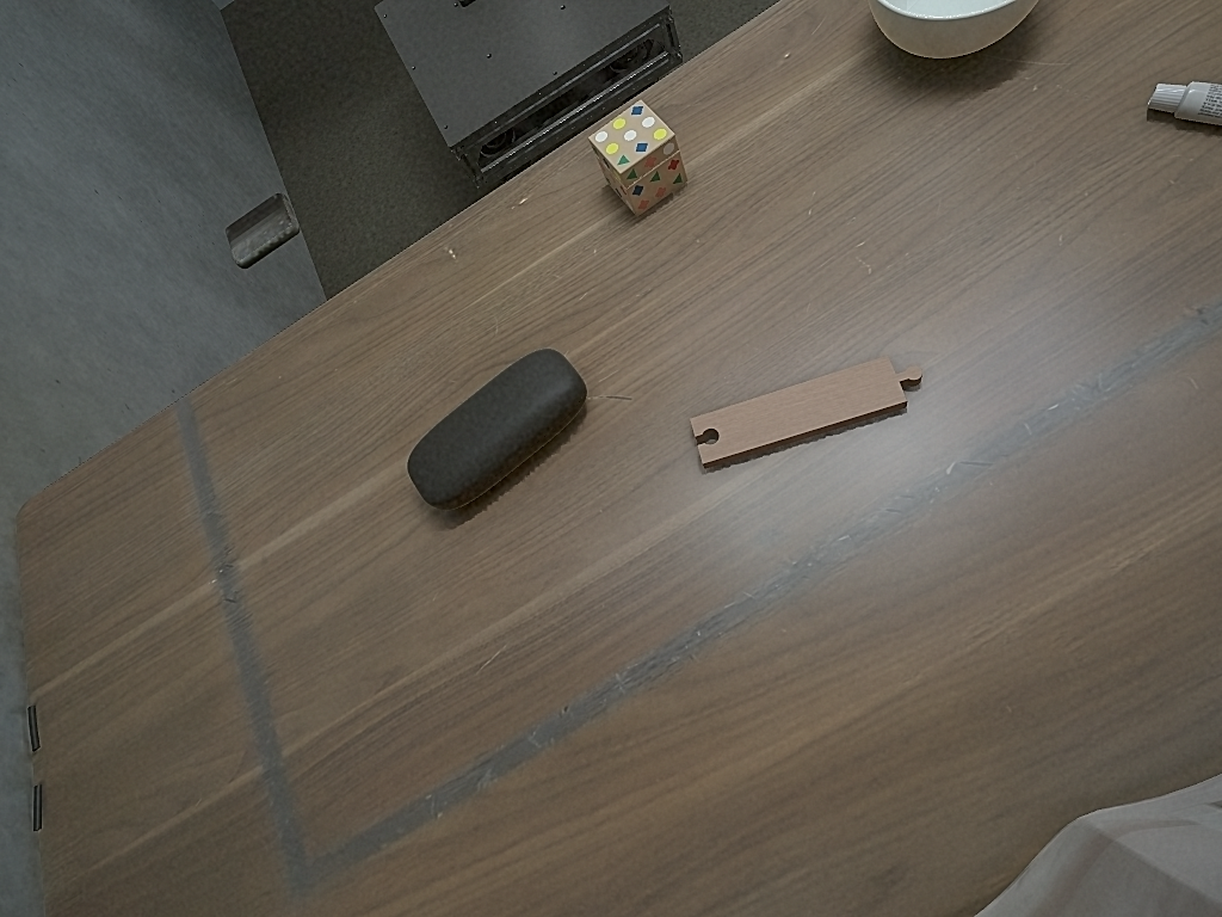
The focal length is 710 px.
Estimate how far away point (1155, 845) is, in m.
0.302
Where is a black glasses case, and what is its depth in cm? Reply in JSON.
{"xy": [510, 418], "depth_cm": 55.3}
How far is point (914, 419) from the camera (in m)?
0.503
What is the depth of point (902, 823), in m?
0.422
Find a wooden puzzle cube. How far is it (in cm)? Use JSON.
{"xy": [652, 157], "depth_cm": 59.4}
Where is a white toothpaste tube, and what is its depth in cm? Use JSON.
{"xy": [1203, 109], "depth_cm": 50.3}
